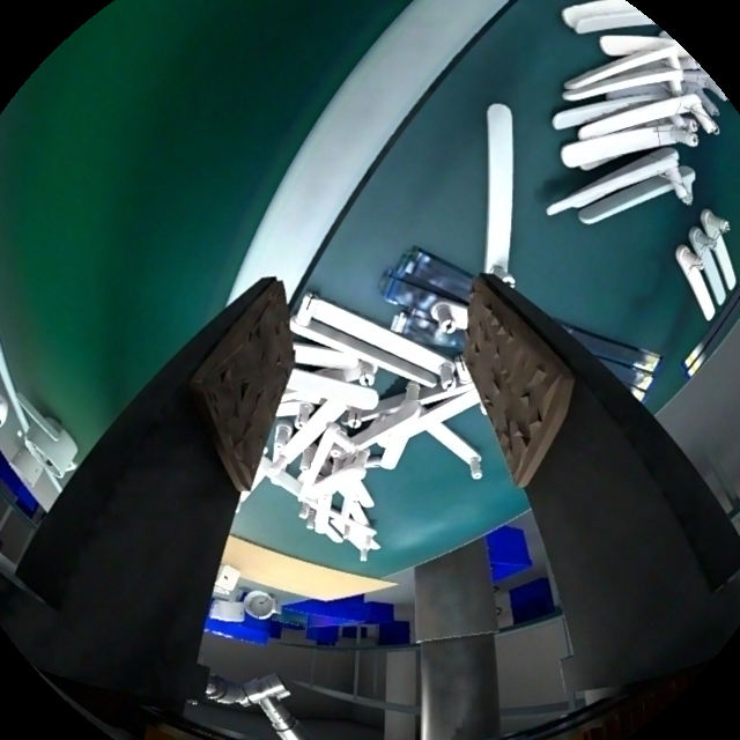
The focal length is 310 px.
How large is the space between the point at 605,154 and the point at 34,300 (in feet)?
1.67

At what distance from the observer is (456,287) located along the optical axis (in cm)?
17.3

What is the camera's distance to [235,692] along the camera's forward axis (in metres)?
0.33

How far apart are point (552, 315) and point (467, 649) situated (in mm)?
522

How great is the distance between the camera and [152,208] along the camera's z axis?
15.3cm

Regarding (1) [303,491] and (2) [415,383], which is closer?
(2) [415,383]

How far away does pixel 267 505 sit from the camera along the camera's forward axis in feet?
1.14

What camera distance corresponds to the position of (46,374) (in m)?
0.25

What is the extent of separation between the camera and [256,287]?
0.218 ft

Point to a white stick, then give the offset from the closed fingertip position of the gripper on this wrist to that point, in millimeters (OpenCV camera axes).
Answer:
(613, 123), offset (130, -122, 12)

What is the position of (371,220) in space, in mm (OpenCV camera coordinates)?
(1, -82, 156)

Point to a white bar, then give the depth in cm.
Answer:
[502,138], 11.9 cm

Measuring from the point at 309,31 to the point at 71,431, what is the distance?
0.57 m

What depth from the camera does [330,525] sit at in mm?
364

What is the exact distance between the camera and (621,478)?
0.03 meters

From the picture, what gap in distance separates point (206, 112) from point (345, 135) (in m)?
0.09

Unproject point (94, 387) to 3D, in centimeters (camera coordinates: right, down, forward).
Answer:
(-31.7, 2.1, 25.6)

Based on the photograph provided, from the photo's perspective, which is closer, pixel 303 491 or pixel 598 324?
pixel 598 324

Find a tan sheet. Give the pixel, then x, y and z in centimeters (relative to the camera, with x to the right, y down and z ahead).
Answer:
(326, 587), at (-10.0, 50.3, 58.8)

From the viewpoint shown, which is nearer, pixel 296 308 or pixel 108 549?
pixel 108 549
